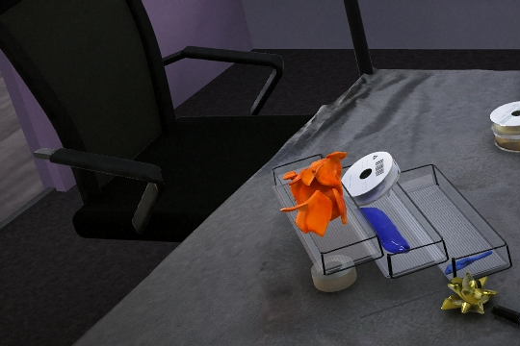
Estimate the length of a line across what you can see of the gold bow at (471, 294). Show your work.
Physical size ≈ 5.0 cm
Opposite edges: (450, 289), (490, 299)
Size in pixels = √((490 − 450)² + (299 − 289)²) = 41 px
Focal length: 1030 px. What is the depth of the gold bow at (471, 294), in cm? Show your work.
Depth = focal length × physical size / size in pixels = 1030 × 5.0 / 41 = 125.6 cm
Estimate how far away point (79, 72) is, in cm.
227.9
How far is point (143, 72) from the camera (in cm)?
245.8
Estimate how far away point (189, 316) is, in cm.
129.8
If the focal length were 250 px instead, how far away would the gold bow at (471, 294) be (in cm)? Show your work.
Depth = focal length × physical size / size in pixels = 250 × 5.0 / 41 = 30.5 cm
